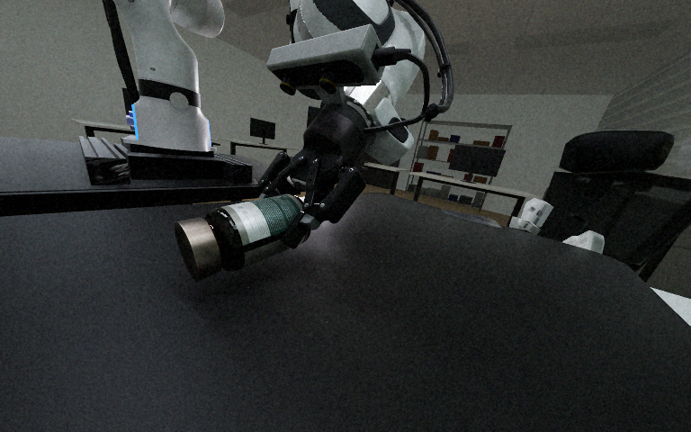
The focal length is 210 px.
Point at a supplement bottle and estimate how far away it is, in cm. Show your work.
Location: (241, 238)
Edge pixels: (216, 242), (295, 216)
Apparent size = √((295 - 216)² + (242 - 216)²) = 83 px
Physical size ≈ 7.6 cm
Distance = focal length × physical size / apparent size = 210 × 7.6 / 83 = 19.2 cm
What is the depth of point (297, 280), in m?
0.240
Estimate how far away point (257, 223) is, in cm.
19.2
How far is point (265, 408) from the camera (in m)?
0.123
